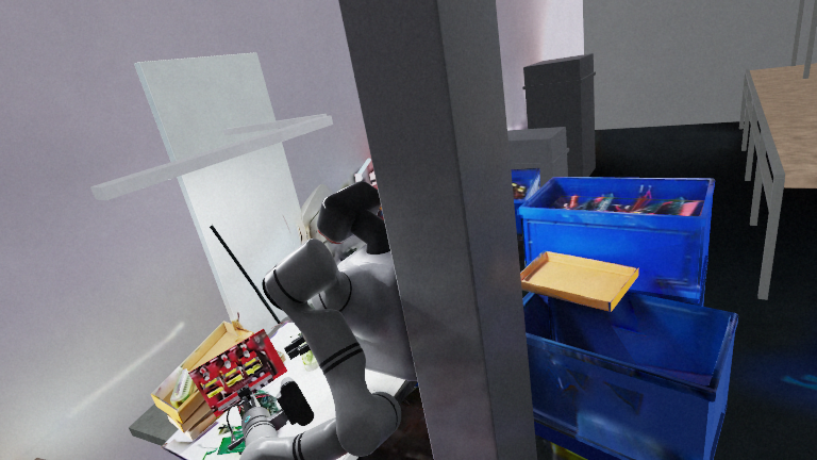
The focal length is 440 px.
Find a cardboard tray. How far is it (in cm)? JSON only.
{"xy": [564, 280], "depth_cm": 145.0}
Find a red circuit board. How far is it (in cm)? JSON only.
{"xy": [245, 356], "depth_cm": 99.9}
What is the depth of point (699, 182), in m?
1.611
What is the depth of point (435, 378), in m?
0.840
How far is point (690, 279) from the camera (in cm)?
141.2
